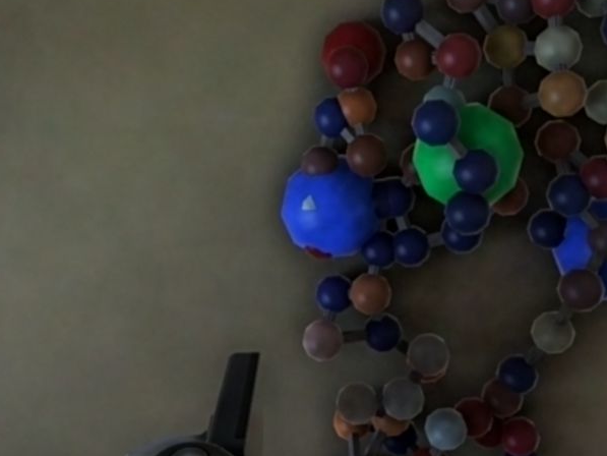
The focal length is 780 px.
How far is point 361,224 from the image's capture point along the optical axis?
0.524 feet

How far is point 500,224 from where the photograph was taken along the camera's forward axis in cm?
17.1

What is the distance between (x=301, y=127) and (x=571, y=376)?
8.5 centimetres

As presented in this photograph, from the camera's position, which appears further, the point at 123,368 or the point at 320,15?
the point at 123,368

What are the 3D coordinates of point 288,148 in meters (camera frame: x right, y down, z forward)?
(-0.003, -0.017, 0.168)

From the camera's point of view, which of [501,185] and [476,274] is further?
[476,274]

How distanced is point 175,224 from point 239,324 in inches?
1.06

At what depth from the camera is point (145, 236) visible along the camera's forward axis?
17.4 cm

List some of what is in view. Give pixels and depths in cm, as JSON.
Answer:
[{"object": "molecule model", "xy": [480, 167], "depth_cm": 14.0}]

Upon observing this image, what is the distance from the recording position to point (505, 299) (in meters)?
0.17

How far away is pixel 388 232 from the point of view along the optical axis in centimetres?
16.7

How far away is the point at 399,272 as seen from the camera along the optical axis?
174mm

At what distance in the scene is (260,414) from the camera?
151mm

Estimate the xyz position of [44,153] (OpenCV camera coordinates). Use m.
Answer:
(-0.055, -0.016, 0.170)

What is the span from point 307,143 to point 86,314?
0.06 m

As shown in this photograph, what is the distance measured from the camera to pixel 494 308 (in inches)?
6.91

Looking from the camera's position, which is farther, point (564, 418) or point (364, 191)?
point (564, 418)
